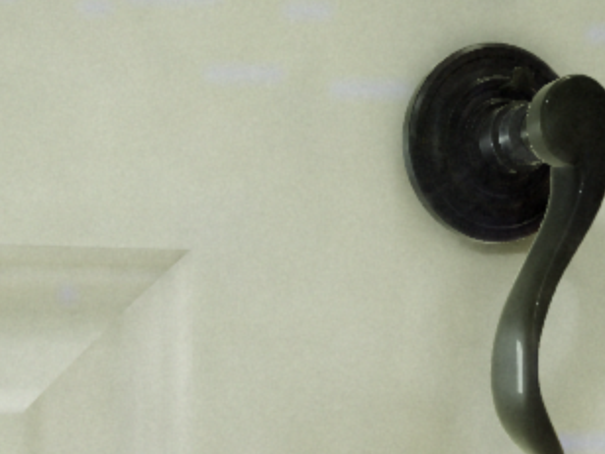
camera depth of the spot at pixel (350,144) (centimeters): 28.5
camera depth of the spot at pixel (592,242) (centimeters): 30.7
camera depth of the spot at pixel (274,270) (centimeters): 27.6
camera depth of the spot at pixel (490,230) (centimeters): 28.9
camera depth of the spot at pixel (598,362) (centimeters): 30.5
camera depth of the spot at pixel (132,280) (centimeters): 27.0
